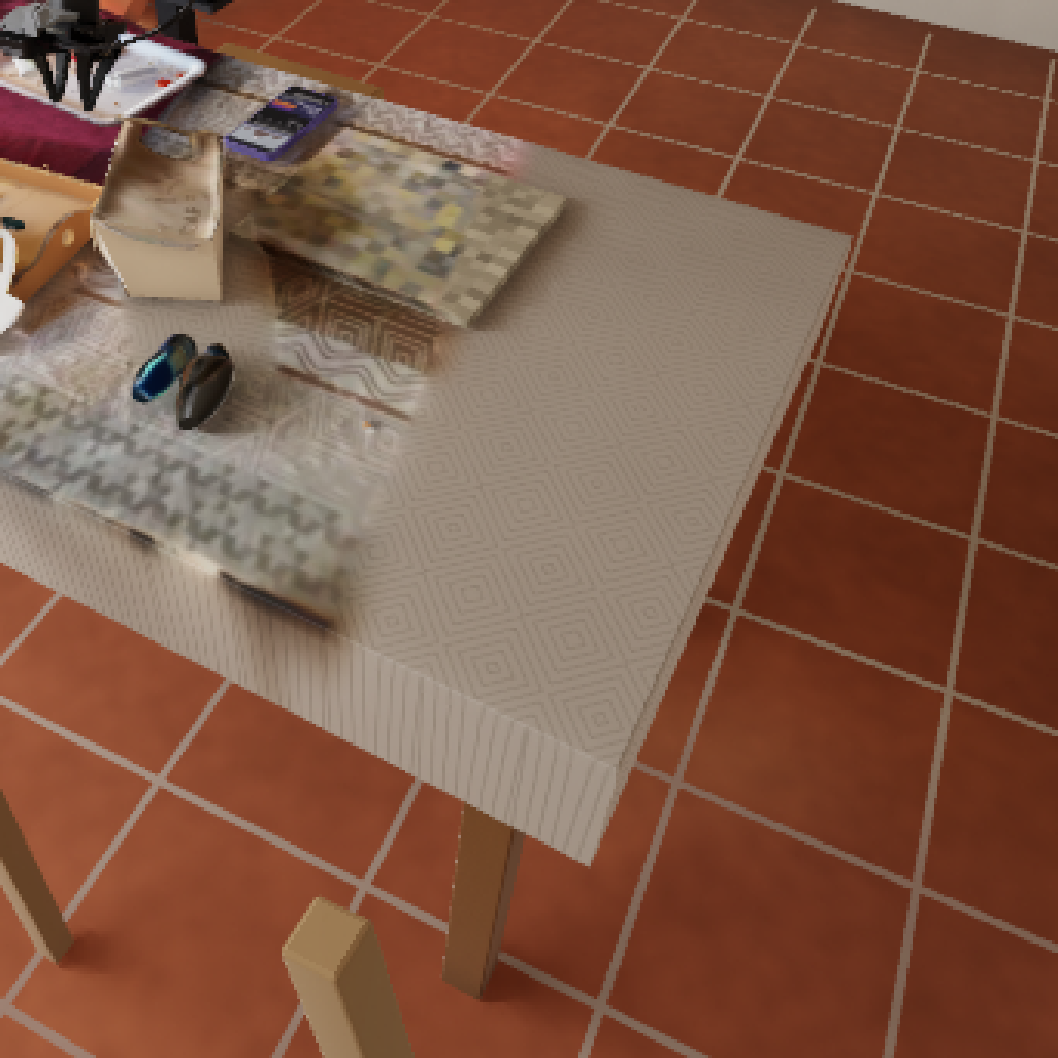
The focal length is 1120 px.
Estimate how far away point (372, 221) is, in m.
1.266
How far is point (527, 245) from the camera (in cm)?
123.8
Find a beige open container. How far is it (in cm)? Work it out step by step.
Location: (159, 221)
Opposite edges: (96, 205), (222, 209)
Apparent span = sqrt((222 - 96)^2 + (209 - 205)^2) = 126 px
Physical span ≈ 13.0 cm
Distance = focal length * physical span / apparent span = 1120 * 13.0 / 126 = 115.6 cm
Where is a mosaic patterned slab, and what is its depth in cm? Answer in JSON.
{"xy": [378, 239], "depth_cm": 124.2}
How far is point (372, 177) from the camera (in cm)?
132.7
